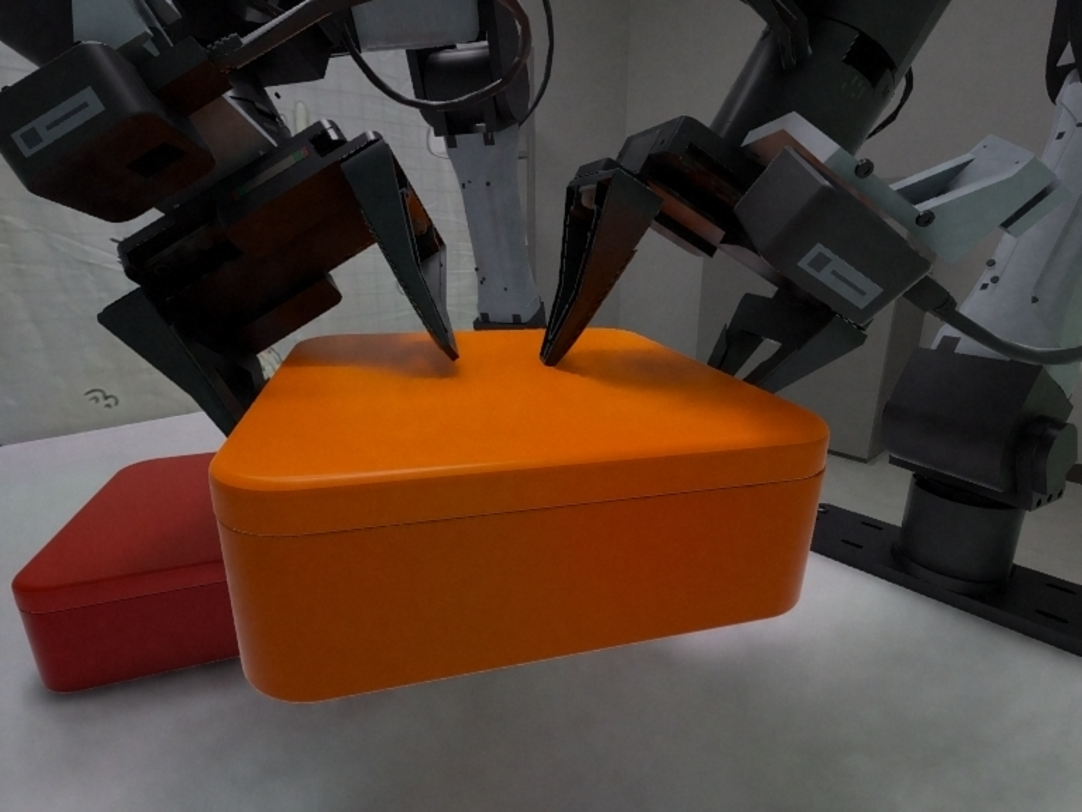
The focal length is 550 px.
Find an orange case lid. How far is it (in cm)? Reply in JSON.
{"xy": [516, 422], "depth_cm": 16.4}
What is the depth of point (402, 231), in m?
0.206
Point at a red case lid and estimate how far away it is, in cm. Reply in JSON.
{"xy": [103, 540], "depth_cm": 31.0}
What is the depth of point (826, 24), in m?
0.193
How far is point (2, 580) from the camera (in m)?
0.384
